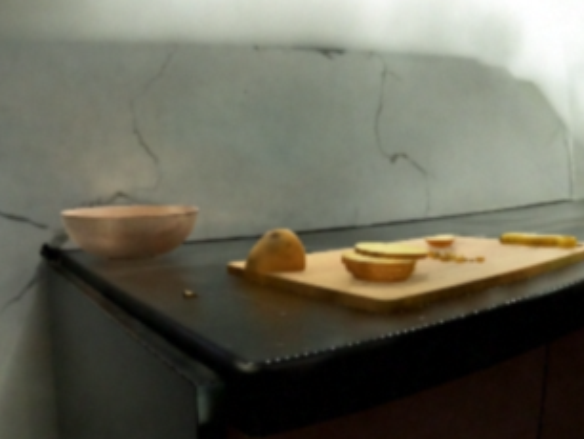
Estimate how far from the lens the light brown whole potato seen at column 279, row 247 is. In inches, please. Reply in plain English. Estimated at 21.2 in.
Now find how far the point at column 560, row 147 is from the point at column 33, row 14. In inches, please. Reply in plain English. About 46.7 in, straight-line.
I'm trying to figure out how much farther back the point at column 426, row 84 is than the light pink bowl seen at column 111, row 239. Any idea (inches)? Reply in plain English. By about 18.2 in.
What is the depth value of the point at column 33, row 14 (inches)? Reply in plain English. Close to 29.0 in.
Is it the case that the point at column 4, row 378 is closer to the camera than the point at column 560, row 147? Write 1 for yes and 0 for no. 1
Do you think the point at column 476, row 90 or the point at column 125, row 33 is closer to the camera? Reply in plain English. The point at column 125, row 33 is the nearer one.
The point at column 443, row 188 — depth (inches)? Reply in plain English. About 44.9 in from the camera.
